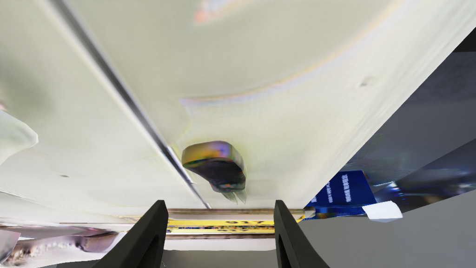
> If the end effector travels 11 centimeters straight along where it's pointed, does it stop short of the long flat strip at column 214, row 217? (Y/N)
N.
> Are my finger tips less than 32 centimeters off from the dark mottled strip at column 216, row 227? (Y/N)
Y.
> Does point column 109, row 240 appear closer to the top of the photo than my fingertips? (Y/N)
N.
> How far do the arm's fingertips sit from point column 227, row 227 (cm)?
Estimated at 25.3 centimeters.
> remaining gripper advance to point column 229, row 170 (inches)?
Close to 0.7 inches.
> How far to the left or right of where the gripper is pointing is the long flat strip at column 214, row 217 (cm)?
Something like 1.8 centimeters left.
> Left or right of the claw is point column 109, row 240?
Confirmed: left.
